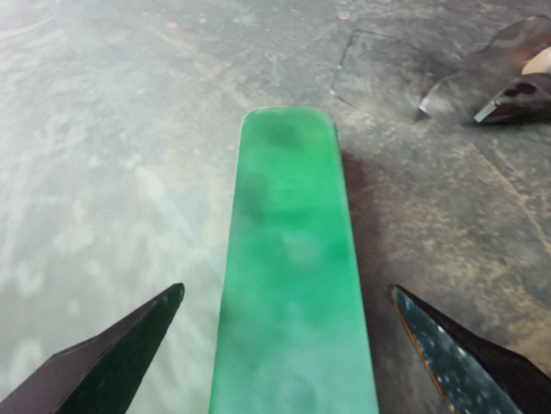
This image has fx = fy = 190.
camera-nearest of pixel [275, 118] and pixel [342, 291]: Pixel [342, 291].
further back: the long green box seen at [297, 363] or pixel [268, 197]: Pixel [268, 197].
viewer distance to pixel [236, 205]: 9.5 centimetres.
camera range to pixel [88, 397]: 4.3 centimetres.
dist the long green box seen at [297, 363] to pixel [268, 197]: 6.8 centimetres.
pixel [286, 305] camera range: 7.7 centimetres.
pixel [328, 238] distance from lens: 8.6 centimetres.
pixel [236, 205]–pixel [275, 118] distance: 5.8 centimetres.
